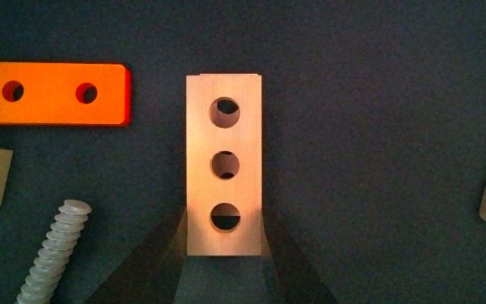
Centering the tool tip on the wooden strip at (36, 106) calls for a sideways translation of 9.2 cm to the left.
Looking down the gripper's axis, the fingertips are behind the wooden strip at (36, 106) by 4.5 cm.
